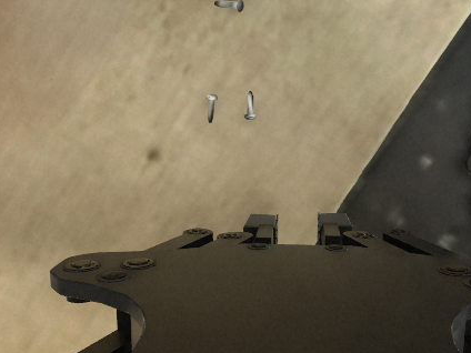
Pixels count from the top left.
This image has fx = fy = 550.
How far the fingers are from the point at (424, 215)?
=> 55 mm
